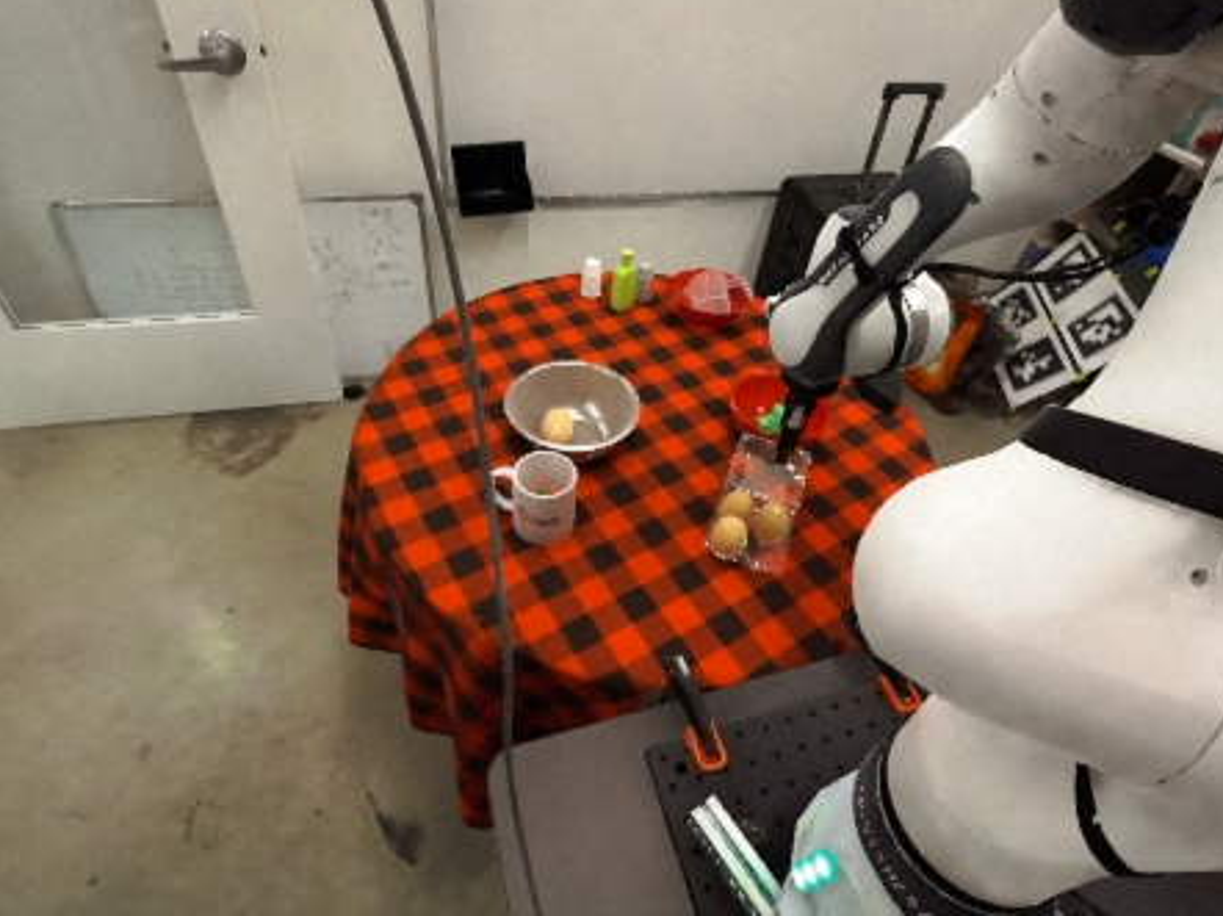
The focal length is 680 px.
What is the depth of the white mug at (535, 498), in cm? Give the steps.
True span ≈ 12.2 cm
Edge pixels: (535, 451), (535, 544)
Apparent span = 544 − 451 = 93 px
Depth = focal length × true span ÷ apparent span = 680 × 12.2 ÷ 93 = 89.2 cm
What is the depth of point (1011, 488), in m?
0.283
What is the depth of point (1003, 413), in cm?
238.6
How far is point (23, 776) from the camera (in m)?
1.302
